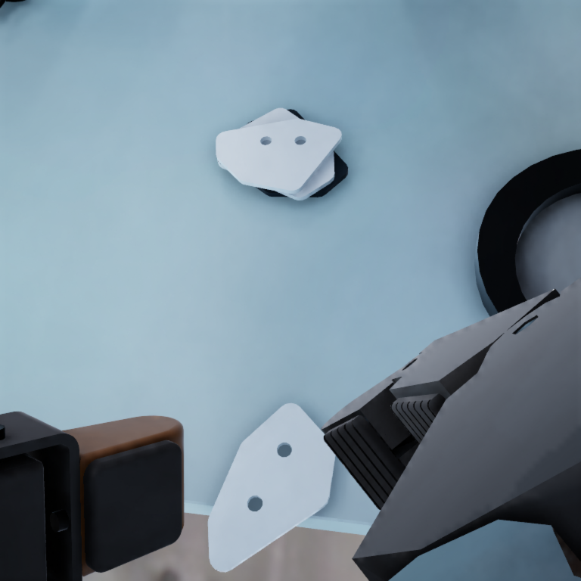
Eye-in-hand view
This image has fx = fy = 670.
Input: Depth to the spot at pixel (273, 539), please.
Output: about 0.283 metres
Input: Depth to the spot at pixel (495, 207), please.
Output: about 0.350 metres
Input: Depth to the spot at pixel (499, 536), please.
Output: about 0.035 metres
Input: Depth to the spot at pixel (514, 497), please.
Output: about 0.038 metres
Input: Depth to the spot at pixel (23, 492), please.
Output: about 0.117 metres
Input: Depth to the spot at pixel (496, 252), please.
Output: about 0.335 metres
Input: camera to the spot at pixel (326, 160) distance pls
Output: about 0.385 metres
